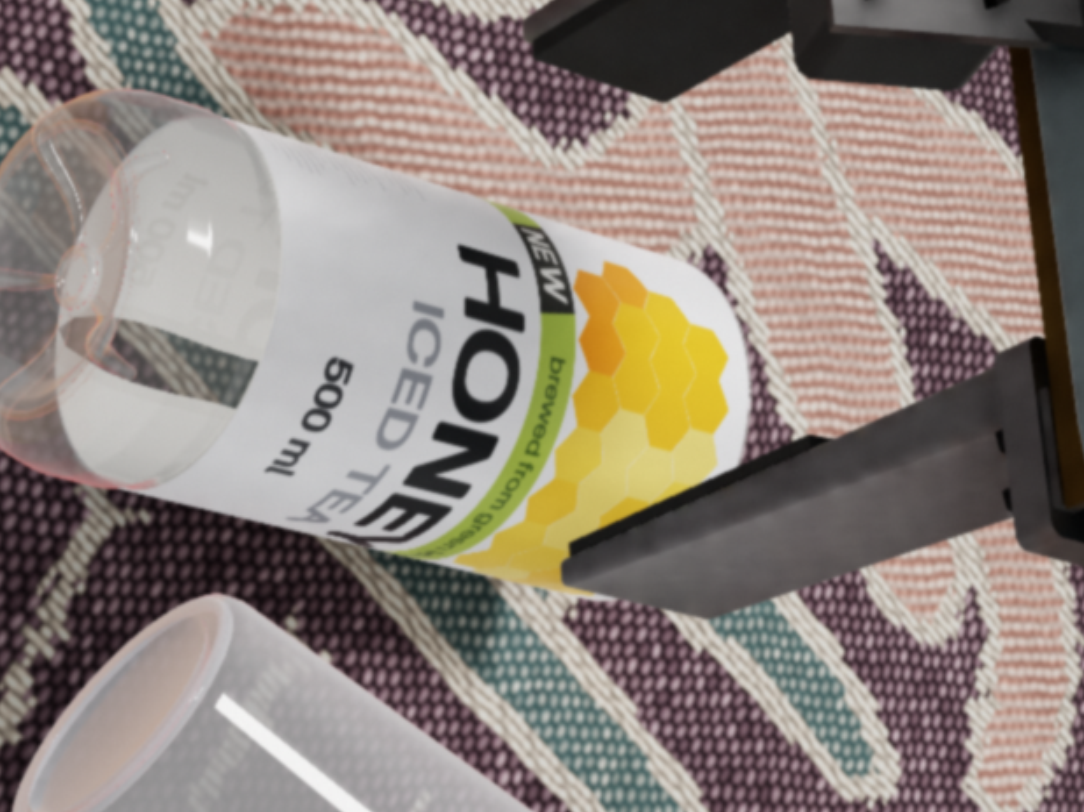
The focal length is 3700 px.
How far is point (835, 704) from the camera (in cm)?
66.5
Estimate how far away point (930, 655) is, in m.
0.686
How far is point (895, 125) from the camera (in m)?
0.705
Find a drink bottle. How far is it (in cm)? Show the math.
Pixel: (465, 358)
Edges: (295, 531), (409, 175)
Size in pixels = sqrt((409 - 295)^2 + (531 - 175)^2) = 374 px
Real size: about 5.6 cm
Distance = focal length * real size / size in pixels = 3700 * 5.6 / 374 = 55.4 cm
